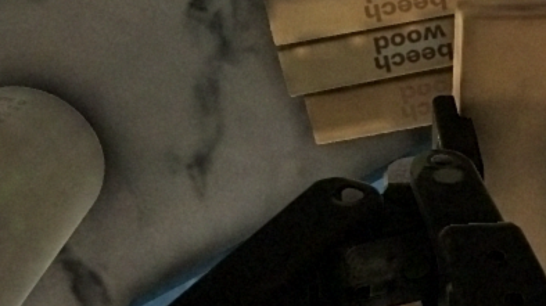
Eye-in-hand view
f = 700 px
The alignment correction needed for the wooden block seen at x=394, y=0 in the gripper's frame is 1 in to the left and 1 in up.
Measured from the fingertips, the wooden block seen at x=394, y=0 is 2 in away.
